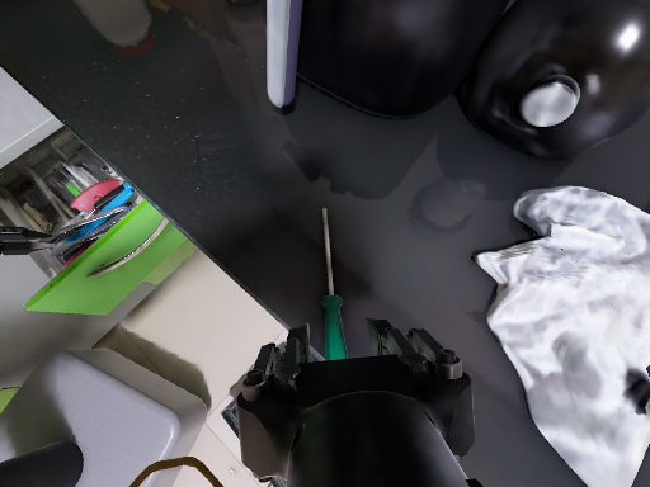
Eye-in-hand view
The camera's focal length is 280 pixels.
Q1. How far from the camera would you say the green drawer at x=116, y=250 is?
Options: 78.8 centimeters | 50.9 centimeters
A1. 50.9 centimeters

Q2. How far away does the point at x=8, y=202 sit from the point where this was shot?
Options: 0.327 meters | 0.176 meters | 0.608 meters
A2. 0.608 meters

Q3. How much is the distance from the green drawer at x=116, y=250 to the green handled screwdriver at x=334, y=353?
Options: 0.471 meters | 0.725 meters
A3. 0.471 meters

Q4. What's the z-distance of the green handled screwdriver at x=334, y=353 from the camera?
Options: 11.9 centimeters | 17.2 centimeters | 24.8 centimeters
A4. 24.8 centimeters

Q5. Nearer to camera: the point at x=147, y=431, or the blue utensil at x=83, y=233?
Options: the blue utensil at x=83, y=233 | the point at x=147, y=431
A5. the blue utensil at x=83, y=233

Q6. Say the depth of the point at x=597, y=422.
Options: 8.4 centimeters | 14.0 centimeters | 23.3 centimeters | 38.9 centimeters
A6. 23.3 centimeters

